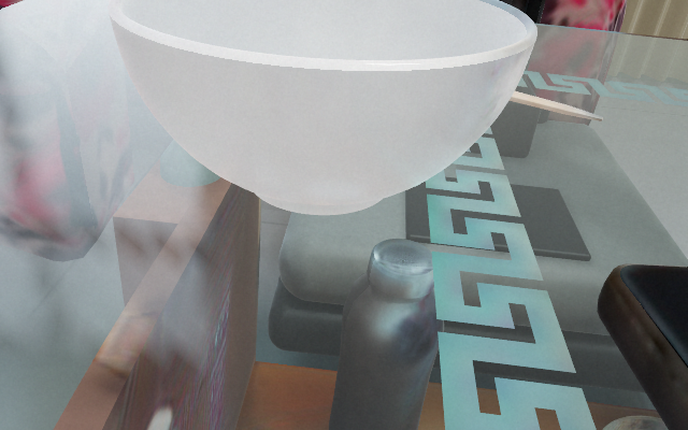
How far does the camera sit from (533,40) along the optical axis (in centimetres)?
15.4

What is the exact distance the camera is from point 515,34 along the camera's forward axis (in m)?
0.18

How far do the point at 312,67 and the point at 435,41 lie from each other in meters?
0.11

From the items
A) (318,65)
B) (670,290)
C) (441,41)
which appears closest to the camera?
(318,65)

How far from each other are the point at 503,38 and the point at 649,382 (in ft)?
0.37

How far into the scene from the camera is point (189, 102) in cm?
13.5

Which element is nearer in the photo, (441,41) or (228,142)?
(228,142)

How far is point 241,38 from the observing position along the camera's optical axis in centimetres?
21.7

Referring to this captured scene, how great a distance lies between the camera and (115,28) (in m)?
0.14

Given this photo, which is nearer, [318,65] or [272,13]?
[318,65]

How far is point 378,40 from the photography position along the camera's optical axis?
0.744 feet

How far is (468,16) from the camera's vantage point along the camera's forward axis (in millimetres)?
205

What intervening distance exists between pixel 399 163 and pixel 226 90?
47 mm

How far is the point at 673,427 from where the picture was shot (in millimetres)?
118

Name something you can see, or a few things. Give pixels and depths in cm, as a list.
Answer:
- wooden chopstick [568, 109]: 27.6 cm

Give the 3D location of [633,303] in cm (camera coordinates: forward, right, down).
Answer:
(13.6, 6.9, 2.1)

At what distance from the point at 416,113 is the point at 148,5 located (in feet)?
0.33

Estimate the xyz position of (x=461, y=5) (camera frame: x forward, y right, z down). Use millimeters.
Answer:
(206, 42, -75)
